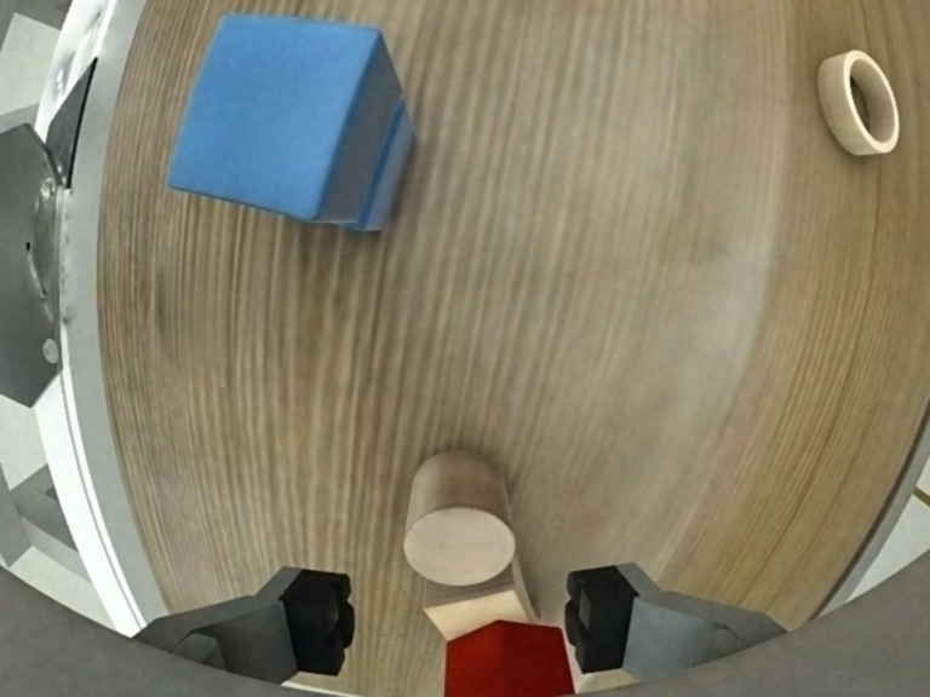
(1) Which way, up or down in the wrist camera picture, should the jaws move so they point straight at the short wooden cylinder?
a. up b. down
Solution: a.
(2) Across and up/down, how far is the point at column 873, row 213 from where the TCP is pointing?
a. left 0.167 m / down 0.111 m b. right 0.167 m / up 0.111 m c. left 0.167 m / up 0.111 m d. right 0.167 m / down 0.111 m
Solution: b.
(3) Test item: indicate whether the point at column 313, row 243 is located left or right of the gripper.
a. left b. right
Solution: a.
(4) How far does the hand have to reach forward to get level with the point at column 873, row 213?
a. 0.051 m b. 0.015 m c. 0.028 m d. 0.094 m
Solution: b.
